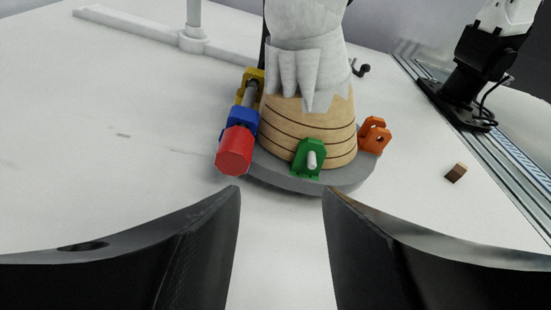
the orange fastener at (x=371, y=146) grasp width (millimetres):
33
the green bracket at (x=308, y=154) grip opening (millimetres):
25
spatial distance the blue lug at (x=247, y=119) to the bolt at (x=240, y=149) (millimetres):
36
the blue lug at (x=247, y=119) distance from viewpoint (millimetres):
188
